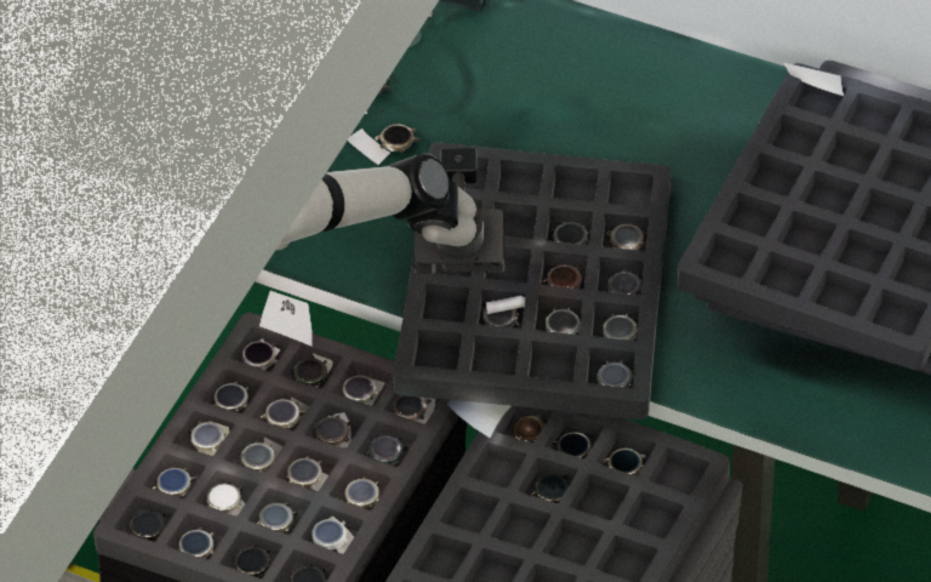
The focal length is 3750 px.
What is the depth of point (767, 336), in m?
4.45
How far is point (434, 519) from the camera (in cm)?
434.2
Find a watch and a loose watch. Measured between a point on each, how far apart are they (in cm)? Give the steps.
Watch: pixel (359, 389), depth ≈ 452.8 cm
Loose watch: pixel (399, 132), depth ≈ 466.4 cm
Offset across the image ≈ 31.9 cm
Depth offset = 466.4 - 452.8 = 13.6 cm
Total distance = √(offset across the image² + depth offset²) = √(31.9² + 13.6²) = 34.7 cm
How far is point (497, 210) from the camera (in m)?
4.34
